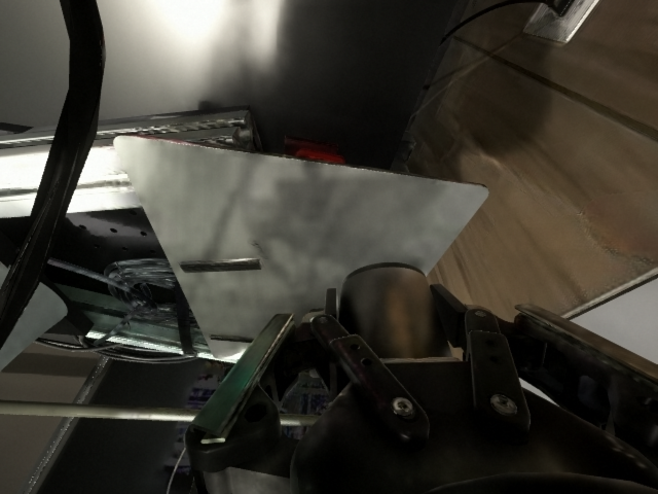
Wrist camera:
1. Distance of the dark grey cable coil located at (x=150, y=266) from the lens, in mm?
Its depth is about 250 mm.
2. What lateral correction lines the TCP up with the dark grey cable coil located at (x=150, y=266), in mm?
Just about 218 mm to the left.
